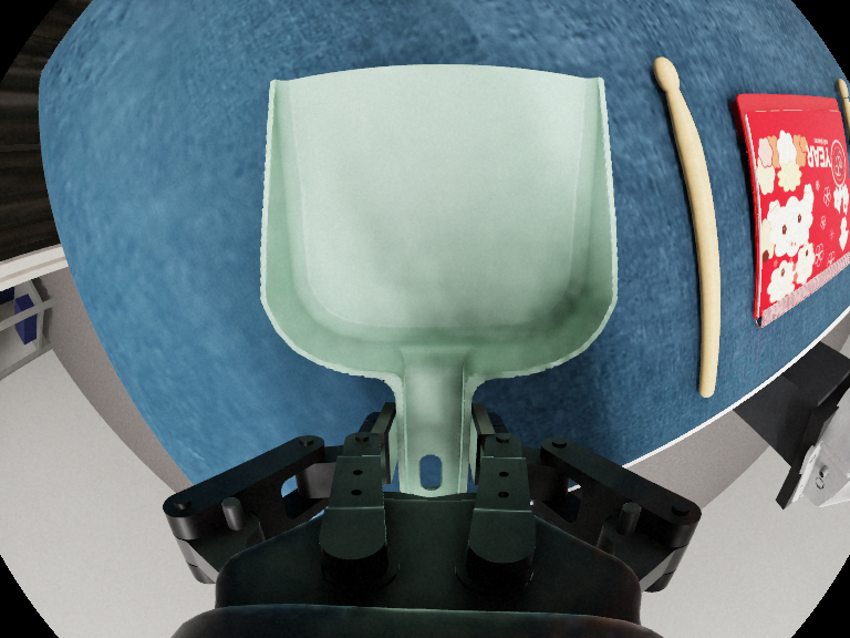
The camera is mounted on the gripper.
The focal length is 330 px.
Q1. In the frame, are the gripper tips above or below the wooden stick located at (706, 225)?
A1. below

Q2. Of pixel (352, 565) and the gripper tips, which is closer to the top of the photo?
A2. the gripper tips

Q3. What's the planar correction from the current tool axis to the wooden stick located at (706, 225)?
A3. right by 16.4cm and up by 10.4cm

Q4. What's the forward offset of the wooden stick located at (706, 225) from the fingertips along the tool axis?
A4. 1.7cm

